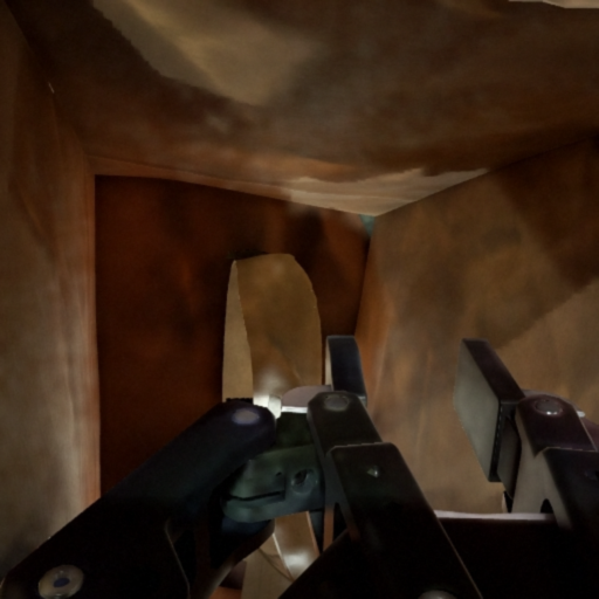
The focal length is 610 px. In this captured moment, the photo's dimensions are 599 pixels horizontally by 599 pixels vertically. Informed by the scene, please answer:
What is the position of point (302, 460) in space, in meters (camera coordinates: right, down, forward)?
(0.001, 0.031, 0.118)

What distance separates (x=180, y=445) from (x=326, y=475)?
0.087 ft

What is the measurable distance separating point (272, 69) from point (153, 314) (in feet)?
1.048

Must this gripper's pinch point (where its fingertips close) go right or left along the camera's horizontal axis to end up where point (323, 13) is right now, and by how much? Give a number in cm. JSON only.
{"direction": "left", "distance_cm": 2.5}

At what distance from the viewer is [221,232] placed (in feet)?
1.461

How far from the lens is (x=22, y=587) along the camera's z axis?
76 mm

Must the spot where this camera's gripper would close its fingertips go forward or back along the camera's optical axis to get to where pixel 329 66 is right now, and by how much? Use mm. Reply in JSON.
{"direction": "back", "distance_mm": 37}

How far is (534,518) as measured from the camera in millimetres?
96

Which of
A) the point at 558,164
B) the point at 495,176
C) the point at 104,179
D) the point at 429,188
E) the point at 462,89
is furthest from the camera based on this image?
the point at 104,179

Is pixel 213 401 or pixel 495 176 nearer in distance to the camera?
pixel 495 176

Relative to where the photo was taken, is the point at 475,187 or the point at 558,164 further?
the point at 475,187

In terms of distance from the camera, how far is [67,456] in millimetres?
147

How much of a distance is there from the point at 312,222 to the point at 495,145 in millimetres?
239

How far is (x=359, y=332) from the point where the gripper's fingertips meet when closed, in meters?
0.284

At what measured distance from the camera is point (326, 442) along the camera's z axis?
0.109 meters

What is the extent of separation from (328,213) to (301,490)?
353 millimetres

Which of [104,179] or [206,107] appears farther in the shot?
[104,179]

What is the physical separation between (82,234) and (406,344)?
18.3 cm

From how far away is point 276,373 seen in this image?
296mm

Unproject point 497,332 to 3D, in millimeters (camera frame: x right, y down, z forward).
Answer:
(80, 13, 243)

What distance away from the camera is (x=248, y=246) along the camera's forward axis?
44.9cm

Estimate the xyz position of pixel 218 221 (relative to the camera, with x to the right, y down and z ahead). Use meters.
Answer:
(-0.060, -0.057, 0.444)

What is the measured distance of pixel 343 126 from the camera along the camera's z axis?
0.189m

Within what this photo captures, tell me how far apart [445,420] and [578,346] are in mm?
99

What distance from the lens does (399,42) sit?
0.367 feet

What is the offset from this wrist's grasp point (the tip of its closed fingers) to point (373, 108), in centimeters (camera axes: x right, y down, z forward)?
(-0.9, -7.1, -0.8)

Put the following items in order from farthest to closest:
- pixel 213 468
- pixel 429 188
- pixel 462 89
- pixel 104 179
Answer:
pixel 104 179 > pixel 429 188 > pixel 462 89 > pixel 213 468
